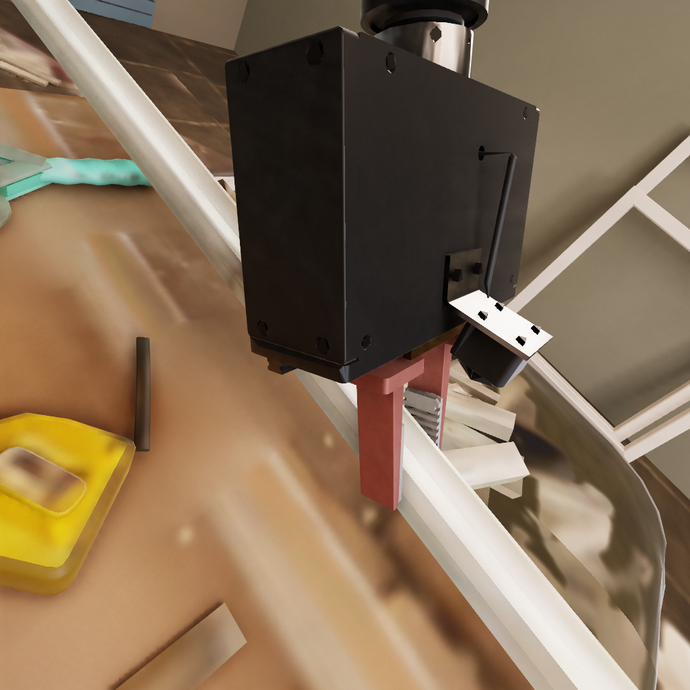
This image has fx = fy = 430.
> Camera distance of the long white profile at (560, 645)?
17.3 centimeters or so.
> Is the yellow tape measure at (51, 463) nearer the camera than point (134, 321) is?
yes
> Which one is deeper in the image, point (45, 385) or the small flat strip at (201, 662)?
I'd go with point (45, 385).
